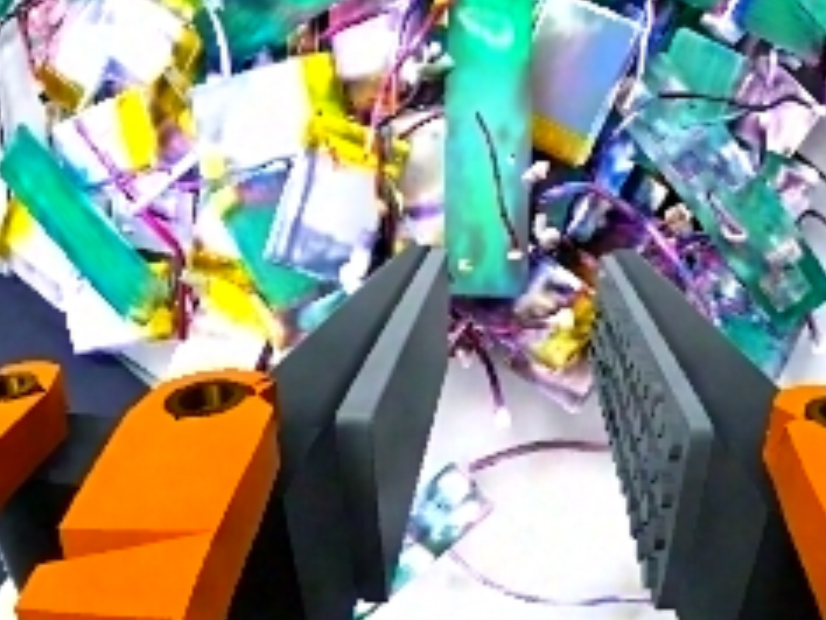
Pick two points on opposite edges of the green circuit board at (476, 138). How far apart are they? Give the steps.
Physical size: about 1.8 cm
Endpoints: (444, 138), (532, 138)
Apparent size = 532 - 444 = 88 px
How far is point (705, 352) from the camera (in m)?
0.063
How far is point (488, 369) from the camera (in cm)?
15.7
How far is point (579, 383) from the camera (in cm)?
15.0
